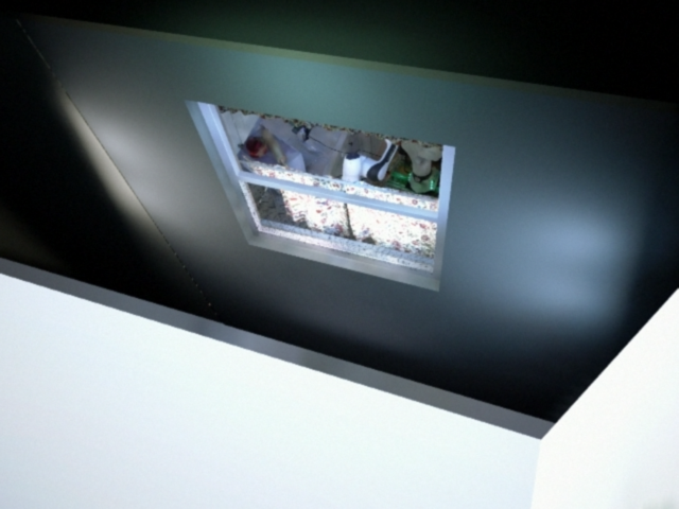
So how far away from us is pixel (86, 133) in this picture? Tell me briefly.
The depth at pixel (86, 133) is 2.27 metres.
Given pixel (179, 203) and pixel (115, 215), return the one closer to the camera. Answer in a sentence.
Between pixel (115, 215) and pixel (179, 203), the nearer to the camera turns out to be pixel (179, 203).
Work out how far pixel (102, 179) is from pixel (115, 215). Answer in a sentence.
In the real scene, pixel (102, 179) and pixel (115, 215) are separated by 0.35 metres, point to point.
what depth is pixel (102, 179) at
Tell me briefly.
From the lens, pixel (102, 179) is about 2.58 metres away.
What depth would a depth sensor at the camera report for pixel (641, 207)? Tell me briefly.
The camera is separated from pixel (641, 207) by 1.55 metres.
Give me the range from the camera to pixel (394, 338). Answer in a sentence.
From the look of it, pixel (394, 338) is 2.99 metres from the camera.
